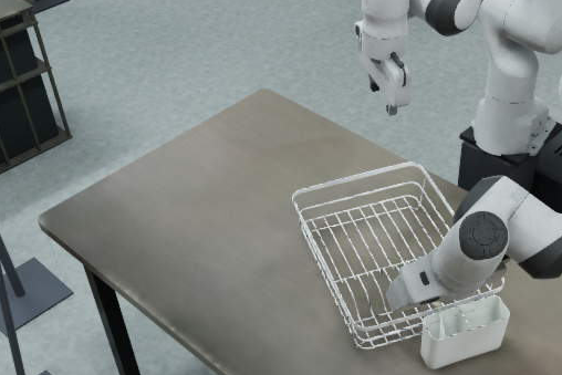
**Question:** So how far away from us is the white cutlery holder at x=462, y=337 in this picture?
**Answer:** Approximately 1.35 m.

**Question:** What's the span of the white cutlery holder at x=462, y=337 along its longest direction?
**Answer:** It's 0.16 m long.

